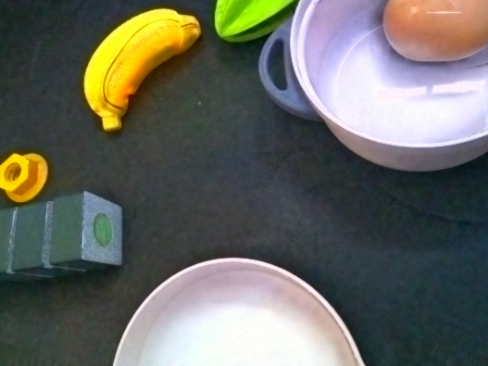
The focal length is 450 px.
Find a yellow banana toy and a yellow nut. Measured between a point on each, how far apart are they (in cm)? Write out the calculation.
Yellow banana toy: at (141, 34), depth ≈ 27.7 cm
Yellow nut: at (26, 175), depth ≈ 29.1 cm
Offset in the image plane ≈ 11.7 cm
Depth offset = 29.1 - 27.7 = 1.4 cm
Total distance = √(offset in the image plane² + depth offset²) = √(11.7² + 1.4²) = 11.8 cm
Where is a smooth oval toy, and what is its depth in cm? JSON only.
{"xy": [438, 21], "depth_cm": 21.3}
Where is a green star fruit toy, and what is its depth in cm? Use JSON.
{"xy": [259, 0], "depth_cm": 26.2}
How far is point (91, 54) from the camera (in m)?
0.329
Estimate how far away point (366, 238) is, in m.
0.230
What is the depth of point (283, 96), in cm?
21.5
